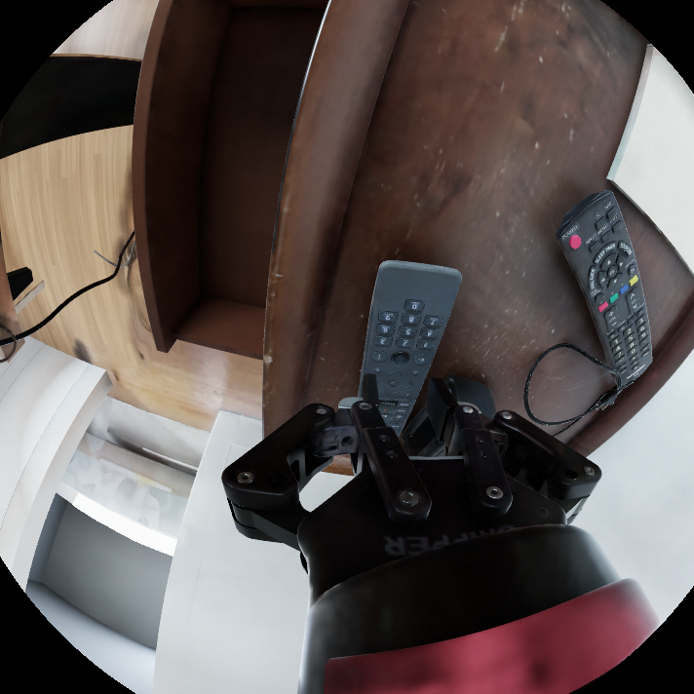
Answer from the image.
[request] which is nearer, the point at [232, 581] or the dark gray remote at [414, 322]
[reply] The dark gray remote at [414, 322].
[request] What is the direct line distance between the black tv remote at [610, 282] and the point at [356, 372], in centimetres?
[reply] About 20.0 centimetres.
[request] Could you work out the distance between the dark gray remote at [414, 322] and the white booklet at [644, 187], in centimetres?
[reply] About 19.3 centimetres.
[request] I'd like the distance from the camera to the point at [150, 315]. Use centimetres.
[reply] About 23.7 centimetres.
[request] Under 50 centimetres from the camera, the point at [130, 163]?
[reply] Nope.
